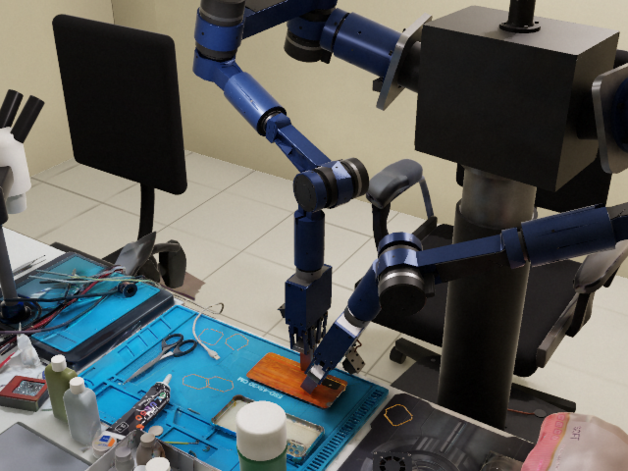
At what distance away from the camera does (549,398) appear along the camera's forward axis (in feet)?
7.85

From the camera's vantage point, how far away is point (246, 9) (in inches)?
54.63

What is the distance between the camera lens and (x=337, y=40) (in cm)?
155.0

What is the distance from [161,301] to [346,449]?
1.663 feet

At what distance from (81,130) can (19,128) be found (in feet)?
3.35

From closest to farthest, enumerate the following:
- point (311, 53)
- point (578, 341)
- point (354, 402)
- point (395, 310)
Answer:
point (395, 310), point (354, 402), point (311, 53), point (578, 341)

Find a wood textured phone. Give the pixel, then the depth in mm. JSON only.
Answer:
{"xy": [274, 377], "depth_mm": 1363}

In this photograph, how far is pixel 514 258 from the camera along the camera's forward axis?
102.2cm

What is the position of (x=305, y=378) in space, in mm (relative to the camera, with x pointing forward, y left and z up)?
(1310, 14, -233)

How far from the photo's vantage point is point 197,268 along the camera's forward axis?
3238 mm

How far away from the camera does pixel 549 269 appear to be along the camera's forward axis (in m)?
2.29

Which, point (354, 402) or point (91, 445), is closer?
point (91, 445)

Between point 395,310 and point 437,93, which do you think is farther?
point 437,93

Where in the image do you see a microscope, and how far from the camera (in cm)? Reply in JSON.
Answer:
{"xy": [6, 169], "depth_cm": 147.7}

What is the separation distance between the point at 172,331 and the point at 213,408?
0.751 feet

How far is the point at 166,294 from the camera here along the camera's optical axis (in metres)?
1.56

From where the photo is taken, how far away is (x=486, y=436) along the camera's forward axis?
125.3cm

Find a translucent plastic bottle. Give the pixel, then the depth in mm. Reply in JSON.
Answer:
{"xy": [78, 405], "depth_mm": 1200}

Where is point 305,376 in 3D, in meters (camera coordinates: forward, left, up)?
(1.365, 0.014, -0.240)

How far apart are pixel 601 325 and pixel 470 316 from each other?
1.47 m
